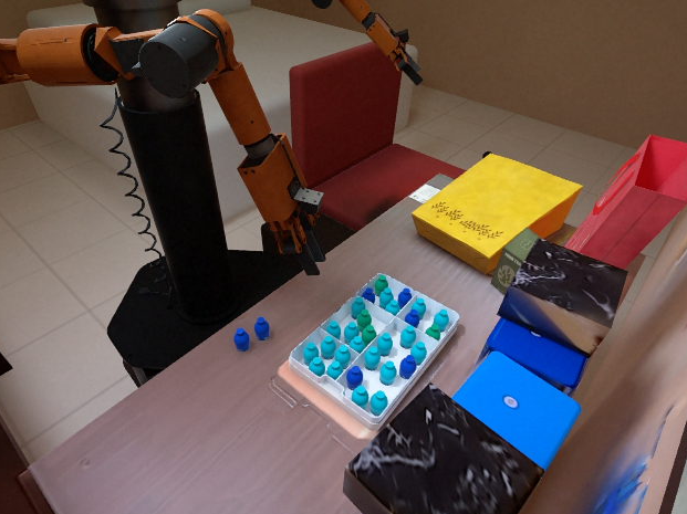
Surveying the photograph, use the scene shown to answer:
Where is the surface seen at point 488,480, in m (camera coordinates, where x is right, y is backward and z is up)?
(0.130, -0.382, -0.202)

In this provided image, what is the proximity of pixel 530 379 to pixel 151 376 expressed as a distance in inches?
39.89

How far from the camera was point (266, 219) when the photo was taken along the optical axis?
22.00 inches

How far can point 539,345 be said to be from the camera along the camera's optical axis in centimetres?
58.0

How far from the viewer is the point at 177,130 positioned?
81.4cm

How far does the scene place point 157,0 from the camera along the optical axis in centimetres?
68.0

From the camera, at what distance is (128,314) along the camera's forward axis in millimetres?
1159

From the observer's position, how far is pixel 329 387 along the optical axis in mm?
624

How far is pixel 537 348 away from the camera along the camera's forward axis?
576 millimetres

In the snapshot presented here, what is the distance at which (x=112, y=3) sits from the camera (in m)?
0.660

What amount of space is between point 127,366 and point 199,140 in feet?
2.373

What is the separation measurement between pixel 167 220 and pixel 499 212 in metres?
0.710

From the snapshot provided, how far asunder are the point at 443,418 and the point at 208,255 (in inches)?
29.78

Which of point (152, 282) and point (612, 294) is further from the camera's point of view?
point (152, 282)

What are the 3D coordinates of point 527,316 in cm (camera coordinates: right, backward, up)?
(25.0, -58.9, -8.2)

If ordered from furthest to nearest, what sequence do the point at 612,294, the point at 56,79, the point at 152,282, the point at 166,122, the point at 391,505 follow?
the point at 152,282 → the point at 166,122 → the point at 612,294 → the point at 56,79 → the point at 391,505

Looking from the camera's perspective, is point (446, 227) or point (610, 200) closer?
point (610, 200)
